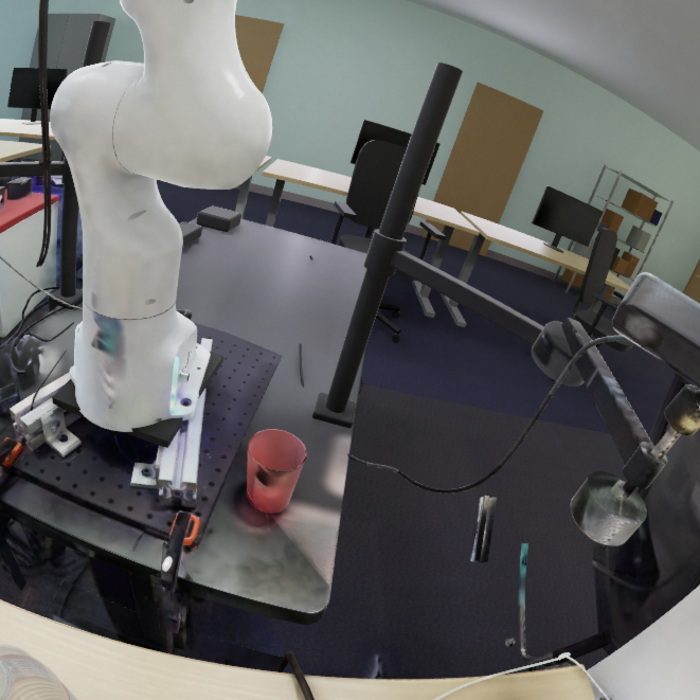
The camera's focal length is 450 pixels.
- Looking at this photo, is the red cup near 283,459 or the spot at 430,627 farther from where the picture was taken?
- The spot at 430,627
- Looking at this photo, is the spot at 99,568 or the spot at 378,506 farther from where the picture was taken?
- The spot at 378,506
- please estimate depth for the spot at 362,592
- 1263 millimetres
- Camera distance of the spot at 298,254?
- 1301 millimetres
- How far is the spot at 489,657 from the red cup near 283,459?
- 1107 millimetres
- Quick one: depth of the spot at 489,657?
- 1121 millimetres
- At what distance from the camera does the spot at 340,623 appear?
- 1151 millimetres
- Calculate the distance from the spot at 378,506 to the spot at 99,568.
- 994 millimetres
